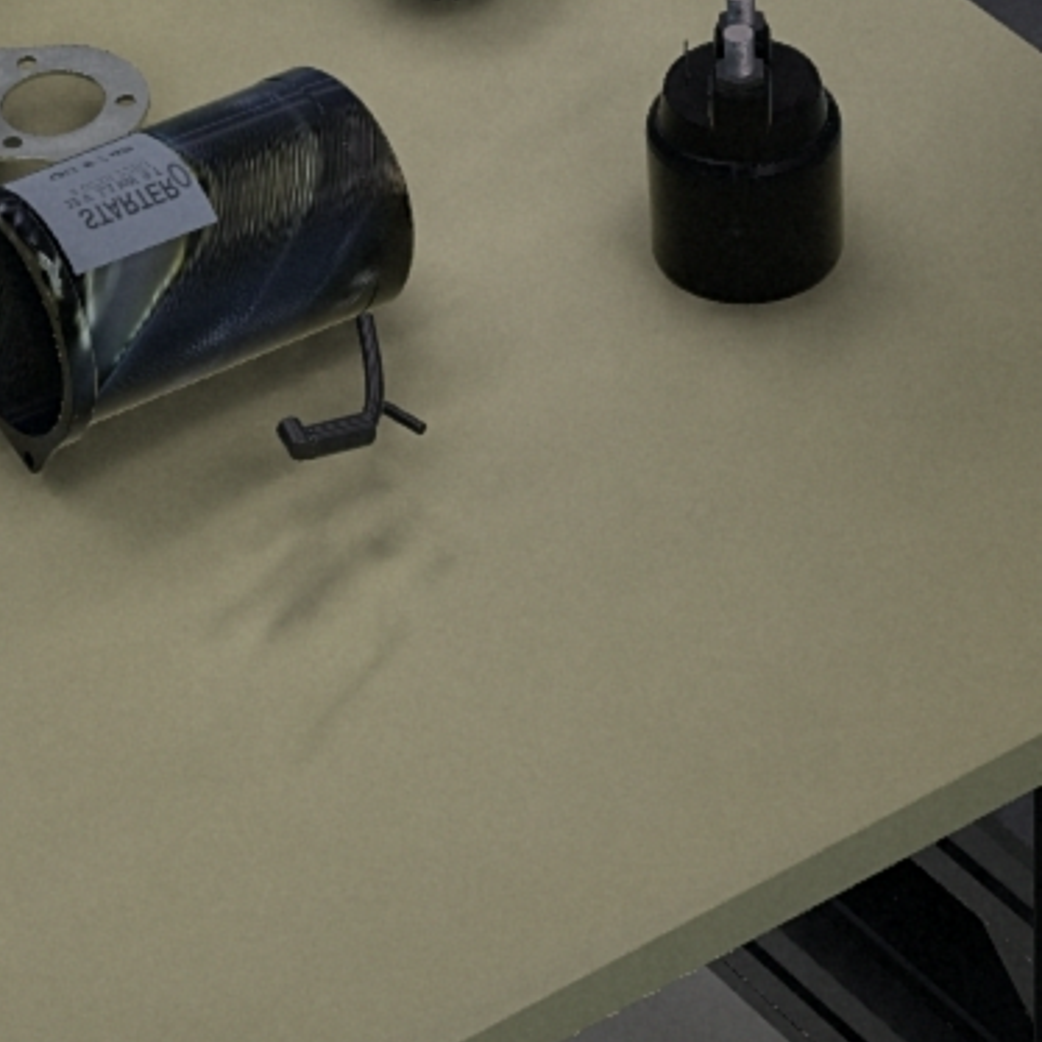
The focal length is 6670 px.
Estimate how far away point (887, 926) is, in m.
2.21
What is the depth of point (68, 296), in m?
1.70
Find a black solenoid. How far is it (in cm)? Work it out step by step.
Pixel: (739, 165)
Endpoints: (646, 143), (840, 143)
Size in the image = 840 - 646 = 194 px
True size ≈ 5.1 cm
Depth = focal length * true size / size in the image = 6670 * 5.1 / 194 = 175.3 cm
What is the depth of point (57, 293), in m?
1.70
